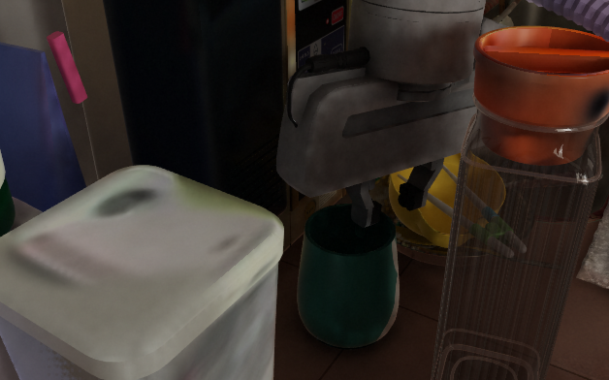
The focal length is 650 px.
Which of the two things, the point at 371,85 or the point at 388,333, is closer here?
the point at 371,85

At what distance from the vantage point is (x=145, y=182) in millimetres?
323

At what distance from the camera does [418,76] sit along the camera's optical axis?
0.41 meters

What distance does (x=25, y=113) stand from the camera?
39.6 centimetres

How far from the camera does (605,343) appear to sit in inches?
19.99

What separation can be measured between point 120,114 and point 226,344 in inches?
9.58

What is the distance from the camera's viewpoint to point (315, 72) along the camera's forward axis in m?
0.40

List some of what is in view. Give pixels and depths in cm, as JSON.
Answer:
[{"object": "clear container", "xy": [522, 243], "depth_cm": 36.0}, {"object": "white training chopsticks", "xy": [432, 200], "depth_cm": 59.3}]

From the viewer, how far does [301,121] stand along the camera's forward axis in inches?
16.16

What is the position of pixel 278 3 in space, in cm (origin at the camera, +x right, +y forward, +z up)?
(-1.8, 44.6, 12.9)

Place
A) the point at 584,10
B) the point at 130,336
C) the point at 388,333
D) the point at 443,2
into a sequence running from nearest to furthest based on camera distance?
the point at 584,10
the point at 130,336
the point at 443,2
the point at 388,333

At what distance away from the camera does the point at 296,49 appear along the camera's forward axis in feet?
1.59

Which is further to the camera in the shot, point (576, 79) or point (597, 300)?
point (597, 300)

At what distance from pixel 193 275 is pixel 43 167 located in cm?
19.1

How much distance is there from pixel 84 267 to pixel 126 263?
17 millimetres

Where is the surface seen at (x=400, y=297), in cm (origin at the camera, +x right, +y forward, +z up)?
(8.3, 55.6, -9.2)

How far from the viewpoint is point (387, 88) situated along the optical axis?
1.398 ft

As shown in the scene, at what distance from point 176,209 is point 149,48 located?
0.521ft
